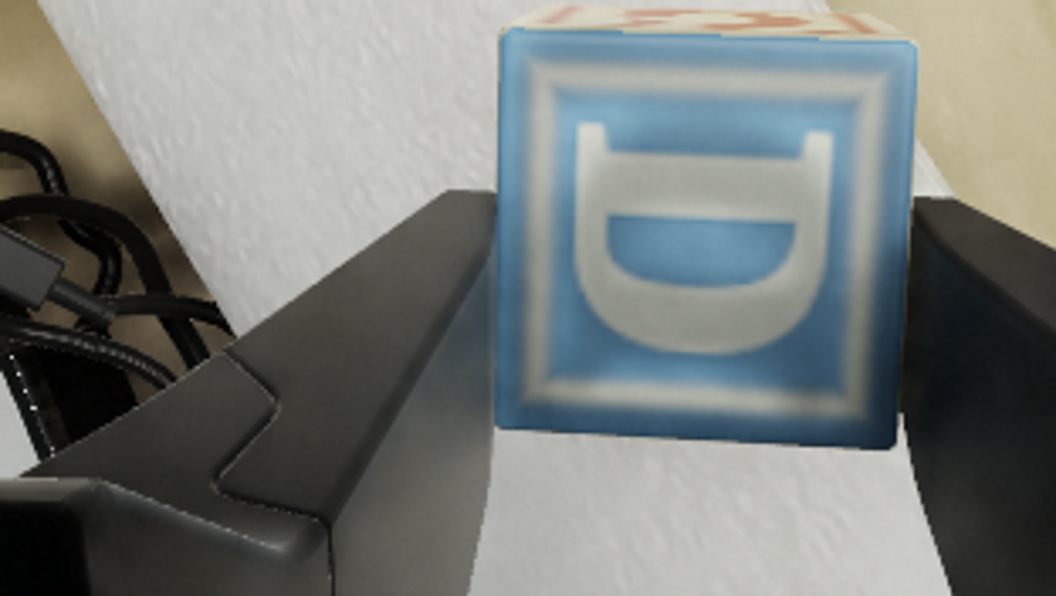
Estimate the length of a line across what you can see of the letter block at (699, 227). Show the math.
True span ≈ 3.1 cm
Edge pixels: (688, 439), (711, 10)
Span in pixels = √((711 − 688)² + (439 − 10)²) = 430 px
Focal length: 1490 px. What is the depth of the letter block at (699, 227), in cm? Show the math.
Depth = focal length × true span / span in pixels = 1490 × 3.1 / 430 = 10.7 cm
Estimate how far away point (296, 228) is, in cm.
25.2
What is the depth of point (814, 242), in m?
0.10
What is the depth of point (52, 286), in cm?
25.0
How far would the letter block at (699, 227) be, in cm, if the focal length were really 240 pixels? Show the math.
Depth = focal length × true span / span in pixels = 240 × 3.1 / 430 = 1.7 cm
